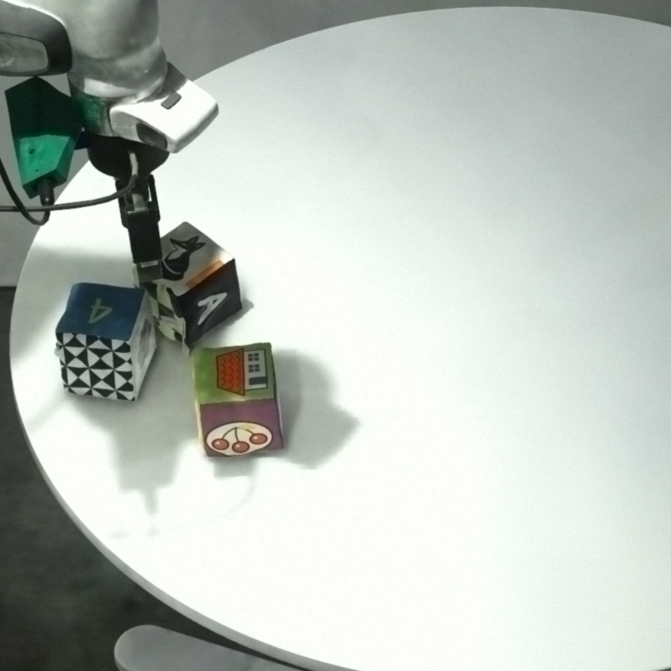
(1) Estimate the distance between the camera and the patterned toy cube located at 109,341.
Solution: 3.05 m
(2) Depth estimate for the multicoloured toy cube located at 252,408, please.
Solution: 2.99 m
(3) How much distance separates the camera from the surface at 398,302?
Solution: 3.19 m
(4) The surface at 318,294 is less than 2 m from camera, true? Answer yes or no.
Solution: No
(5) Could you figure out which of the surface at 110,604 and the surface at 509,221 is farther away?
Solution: The surface at 110,604
